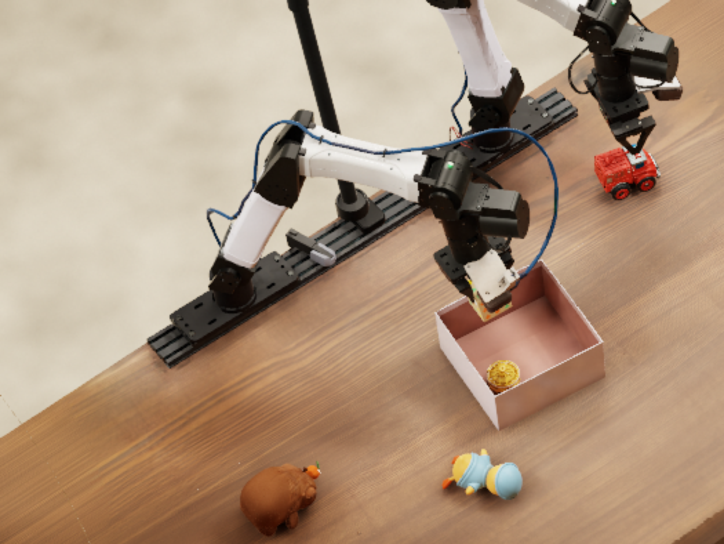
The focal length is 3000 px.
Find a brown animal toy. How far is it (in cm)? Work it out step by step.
Pixel: (262, 500)
Opposite edges: (240, 508), (315, 491)
Size in the image = sqrt((315 - 240)^2 + (508 - 491)^2) = 77 px
Actual size: about 11.4 cm
Distance = focal length * actual size / size in the image = 3000 * 11.4 / 77 = 444.2 cm
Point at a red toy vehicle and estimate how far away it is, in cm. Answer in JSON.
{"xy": [621, 164], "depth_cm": 472.0}
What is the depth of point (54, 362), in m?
5.621
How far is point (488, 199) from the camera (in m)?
4.299
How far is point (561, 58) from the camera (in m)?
5.930
